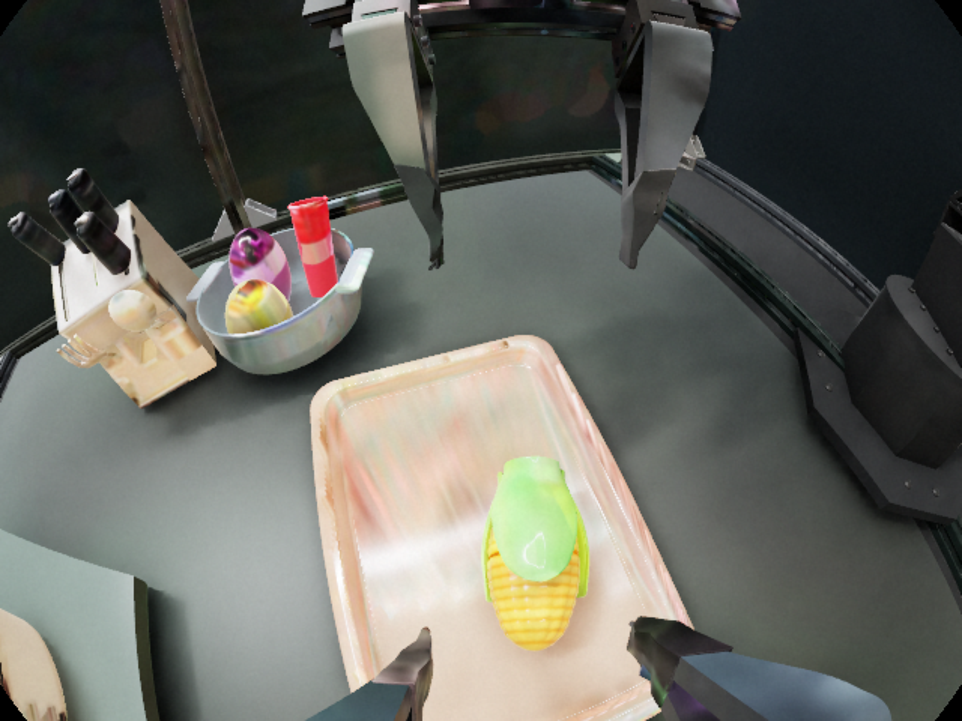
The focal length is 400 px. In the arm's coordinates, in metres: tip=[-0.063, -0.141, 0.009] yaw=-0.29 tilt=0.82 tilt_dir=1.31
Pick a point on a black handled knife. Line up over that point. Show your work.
Black handled knife: at (47, 245)
Where the gripper would land: (525, 639)
Offset right in the image ~ -0.267 m
Offset up in the image ~ 0.133 m
Image right, in the arm's axes = (cos(yaw), sin(yaw)) = (cos(-0.29), sin(-0.29)) = (0.958, -0.286)
Image up, in the arm's axes = (-sin(yaw), cos(yaw)) = (0.286, 0.958)
Move = offset right * image right + offset up * image up = -0.267 * (0.958, -0.286) + 0.133 * (0.286, 0.958) = (-0.218, 0.204) m
Goal = tip + move = (-0.063, -0.141) + (-0.218, 0.204) = (-0.281, 0.063) m
Distance to move = sqrt((-0.218)**2 + 0.204**2) = 0.299 m
Lined up before moving (within 0.02 m)? 0.299 >= 0.02, so no
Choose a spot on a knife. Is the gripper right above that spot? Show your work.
Knife: at (107, 247)
Where the gripper would land: (525, 639)
Offset right in the image ~ -0.204 m
Offset up in the image ~ 0.132 m
Image right, in the arm's axes = (cos(yaw), sin(yaw)) = (cos(-0.29), sin(-0.29)) = (0.958, -0.286)
Image up, in the arm's axes = (-sin(yaw), cos(yaw)) = (0.286, 0.958)
Move = offset right * image right + offset up * image up = -0.204 * (0.958, -0.286) + 0.132 * (0.286, 0.958) = (-0.158, 0.185) m
Goal = tip + move = (-0.063, -0.141) + (-0.158, 0.185) = (-0.221, 0.044) m
Distance to move = sqrt((-0.158)**2 + 0.185**2) = 0.243 m
Lined up (within 0.02 m)? 0.243 >= 0.02, so no
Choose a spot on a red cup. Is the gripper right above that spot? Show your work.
Red cup: at (316, 259)
Where the gripper would land: (525, 639)
Offset right in the image ~ -0.130 m
Offset up in the image ~ 0.220 m
Image right, in the arm's axes = (cos(yaw), sin(yaw)) = (cos(-0.29), sin(-0.29)) = (0.958, -0.286)
Image up, in the arm's axes = (-sin(yaw), cos(yaw)) = (0.286, 0.958)
Move = offset right * image right + offset up * image up = -0.130 * (0.958, -0.286) + 0.220 * (0.286, 0.958) = (-0.062, 0.248) m
Goal = tip + move = (-0.063, -0.141) + (-0.062, 0.248) = (-0.125, 0.107) m
Distance to move = sqrt((-0.062)**2 + 0.248**2) = 0.256 m
Lined up (within 0.02 m)? 0.256 >= 0.02, so no
